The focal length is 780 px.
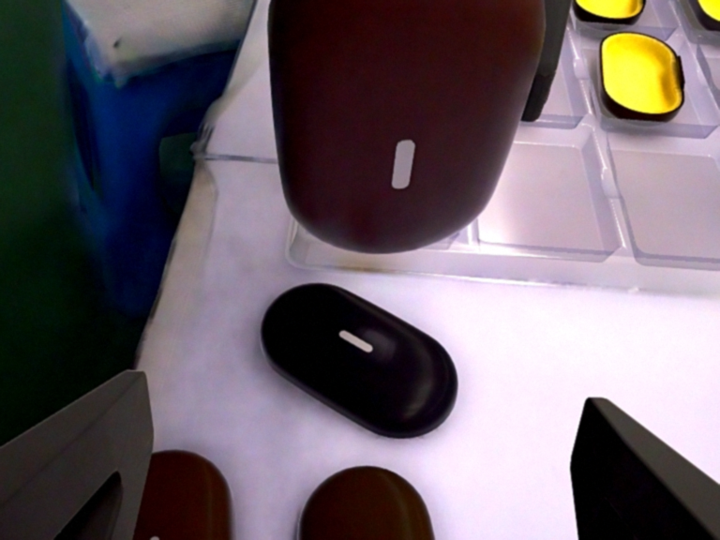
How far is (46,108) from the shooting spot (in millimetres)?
1707

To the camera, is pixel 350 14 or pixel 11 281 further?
pixel 11 281

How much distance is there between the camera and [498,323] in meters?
0.33

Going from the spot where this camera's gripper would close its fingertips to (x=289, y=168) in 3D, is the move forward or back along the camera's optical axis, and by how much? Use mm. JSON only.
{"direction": "forward", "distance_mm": 29}

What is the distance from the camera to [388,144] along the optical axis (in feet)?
0.44

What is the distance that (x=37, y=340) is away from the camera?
4.196 feet

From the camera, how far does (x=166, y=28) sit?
1074 millimetres

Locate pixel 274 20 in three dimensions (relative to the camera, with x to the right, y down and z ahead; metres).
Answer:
(-0.013, -0.038, 0.119)

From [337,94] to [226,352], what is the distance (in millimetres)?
207

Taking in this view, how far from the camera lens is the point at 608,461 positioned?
0.10 metres

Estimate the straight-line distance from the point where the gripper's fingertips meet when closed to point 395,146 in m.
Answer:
0.05

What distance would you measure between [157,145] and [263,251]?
2.743 feet

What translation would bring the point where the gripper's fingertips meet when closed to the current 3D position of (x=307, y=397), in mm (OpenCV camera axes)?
(-21, 28, 185)

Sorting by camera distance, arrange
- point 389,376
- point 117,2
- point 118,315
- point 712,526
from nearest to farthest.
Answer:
1. point 712,526
2. point 389,376
3. point 117,2
4. point 118,315

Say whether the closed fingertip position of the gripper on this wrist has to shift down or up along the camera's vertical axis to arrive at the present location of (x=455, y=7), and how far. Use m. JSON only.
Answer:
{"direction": "up", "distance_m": 0.059}

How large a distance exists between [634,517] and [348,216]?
0.08 m

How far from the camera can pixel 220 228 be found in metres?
0.36

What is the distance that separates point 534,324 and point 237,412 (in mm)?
130

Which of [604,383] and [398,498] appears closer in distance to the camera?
[398,498]

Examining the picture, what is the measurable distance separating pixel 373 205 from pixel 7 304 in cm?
132.5

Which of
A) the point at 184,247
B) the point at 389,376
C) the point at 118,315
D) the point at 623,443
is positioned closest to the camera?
the point at 623,443

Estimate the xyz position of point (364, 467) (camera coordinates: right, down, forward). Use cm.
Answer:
(0.1, 6.8, 26.7)

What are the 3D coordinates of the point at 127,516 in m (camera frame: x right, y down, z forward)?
(-0.032, 0.034, 0.108)

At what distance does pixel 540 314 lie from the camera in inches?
13.21

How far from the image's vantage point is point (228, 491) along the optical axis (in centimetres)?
26.0

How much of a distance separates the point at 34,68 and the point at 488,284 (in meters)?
1.74

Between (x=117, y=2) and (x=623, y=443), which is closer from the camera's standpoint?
(x=623, y=443)
